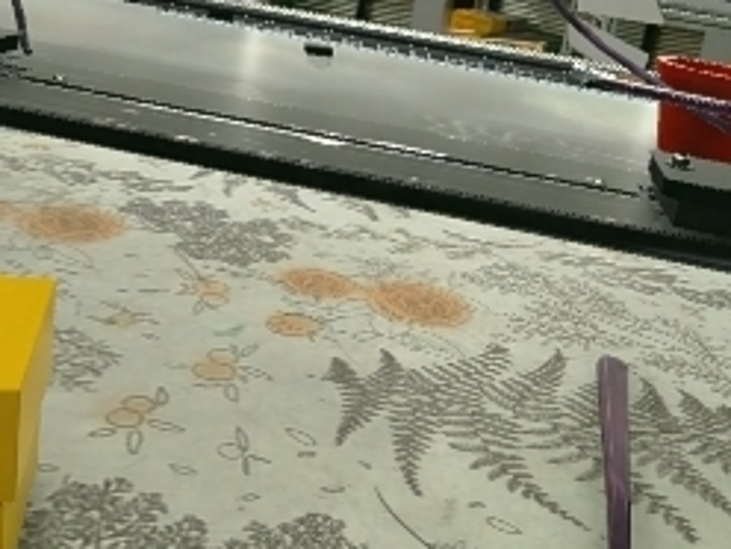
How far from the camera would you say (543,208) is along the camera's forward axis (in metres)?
0.488

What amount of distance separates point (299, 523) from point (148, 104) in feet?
1.337

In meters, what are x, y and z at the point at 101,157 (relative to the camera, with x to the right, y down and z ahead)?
(-0.137, -0.061, 0.463)

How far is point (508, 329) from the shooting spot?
0.344 m

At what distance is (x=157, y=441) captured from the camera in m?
0.245

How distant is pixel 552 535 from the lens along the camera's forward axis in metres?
0.234

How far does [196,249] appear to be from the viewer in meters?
0.370

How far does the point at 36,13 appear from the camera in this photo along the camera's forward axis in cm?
83.8

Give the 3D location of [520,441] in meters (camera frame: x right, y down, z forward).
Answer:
(0.046, 0.048, 0.272)

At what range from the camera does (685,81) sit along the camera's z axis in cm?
65.0

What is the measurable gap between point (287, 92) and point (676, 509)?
1.609ft

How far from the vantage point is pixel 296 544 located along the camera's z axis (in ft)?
0.711

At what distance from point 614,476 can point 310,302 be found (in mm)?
136

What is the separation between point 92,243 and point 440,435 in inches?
6.68

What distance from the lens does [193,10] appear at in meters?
1.029

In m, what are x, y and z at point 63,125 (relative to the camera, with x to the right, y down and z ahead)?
(-0.175, -0.087, 0.514)
